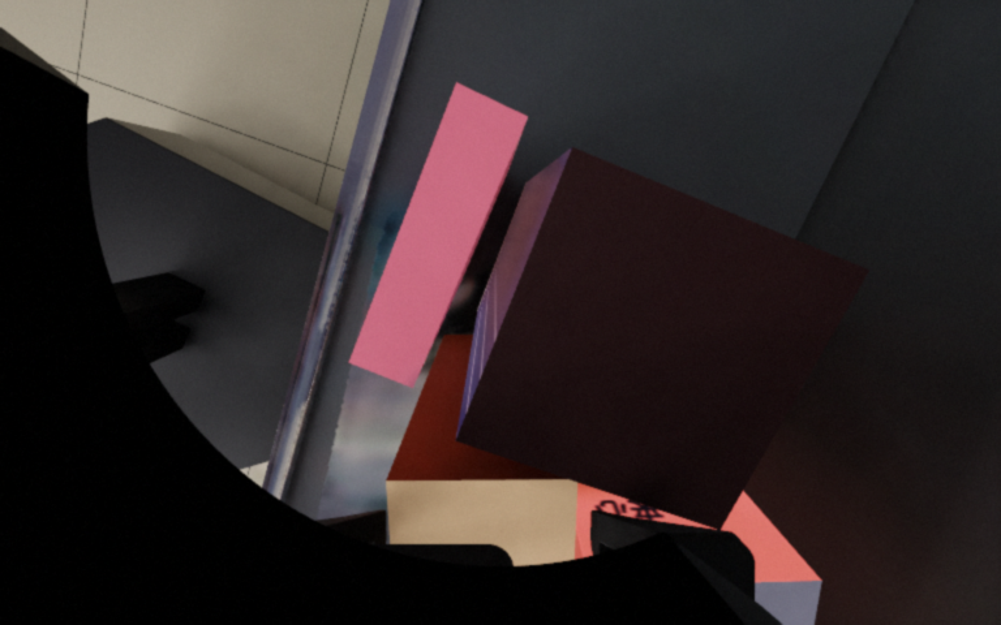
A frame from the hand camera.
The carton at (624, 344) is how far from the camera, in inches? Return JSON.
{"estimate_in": 5.6}
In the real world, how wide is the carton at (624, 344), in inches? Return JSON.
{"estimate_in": 5.3}
